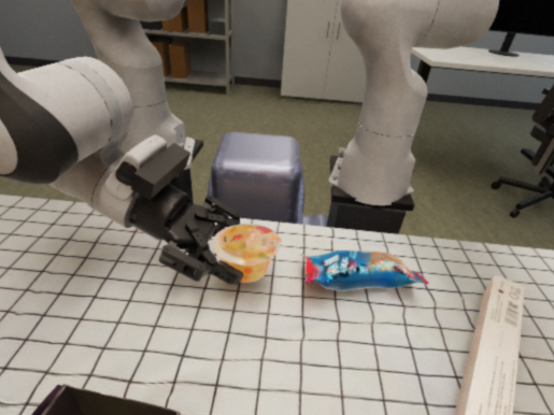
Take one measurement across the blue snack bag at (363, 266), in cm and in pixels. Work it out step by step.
Physical size ≈ 5.6 cm
Opposite edges: (363, 250), (365, 288)
Apparent size = √((365 - 363)² + (288 - 250)²) = 38 px
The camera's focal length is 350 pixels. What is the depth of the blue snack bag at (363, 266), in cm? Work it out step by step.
Distance = focal length × physical size / apparent size = 350 × 5.6 / 38 = 51.6 cm
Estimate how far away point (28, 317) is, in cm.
44.2
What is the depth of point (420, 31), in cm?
53.7
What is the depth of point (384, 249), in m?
0.611
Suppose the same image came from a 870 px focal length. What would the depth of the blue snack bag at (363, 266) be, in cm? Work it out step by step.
Distance = focal length × physical size / apparent size = 870 × 5.6 / 38 = 128.2 cm
